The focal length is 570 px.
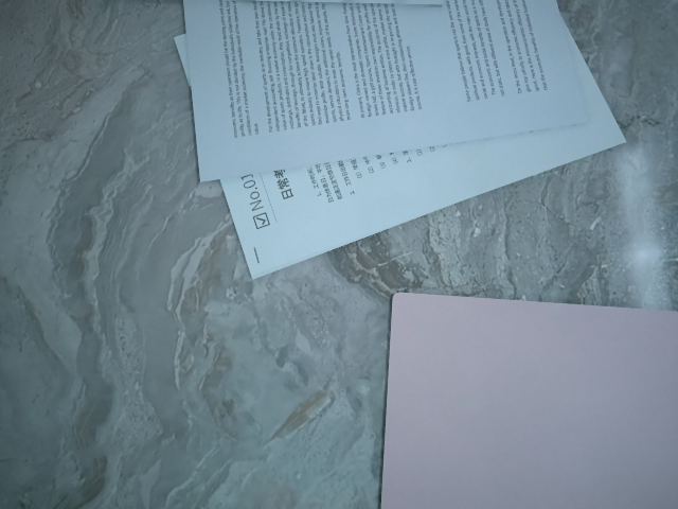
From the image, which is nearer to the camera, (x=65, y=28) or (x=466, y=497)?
(x=466, y=497)

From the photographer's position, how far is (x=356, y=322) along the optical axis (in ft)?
1.34

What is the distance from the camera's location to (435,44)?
1.476ft

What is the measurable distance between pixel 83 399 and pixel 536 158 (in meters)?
0.37

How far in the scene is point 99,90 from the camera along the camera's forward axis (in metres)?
0.46

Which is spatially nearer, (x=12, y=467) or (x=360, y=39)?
(x=12, y=467)

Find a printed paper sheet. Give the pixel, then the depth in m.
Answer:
(308,60), 0.451 m

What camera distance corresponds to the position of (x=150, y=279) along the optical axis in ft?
1.38

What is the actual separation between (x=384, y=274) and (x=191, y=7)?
0.27m

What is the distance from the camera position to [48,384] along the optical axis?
407 mm

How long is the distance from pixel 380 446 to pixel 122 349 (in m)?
0.20

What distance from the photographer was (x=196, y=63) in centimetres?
45.5

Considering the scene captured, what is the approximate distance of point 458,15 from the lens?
455mm

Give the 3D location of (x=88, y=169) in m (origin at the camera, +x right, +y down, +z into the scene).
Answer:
(-0.195, -0.066, 0.443)

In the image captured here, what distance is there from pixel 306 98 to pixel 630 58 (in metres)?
0.26

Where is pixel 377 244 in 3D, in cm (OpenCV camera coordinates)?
(2.8, -0.7, 42.0)

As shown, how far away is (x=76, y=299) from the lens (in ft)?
1.38

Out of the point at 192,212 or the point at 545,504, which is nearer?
the point at 545,504
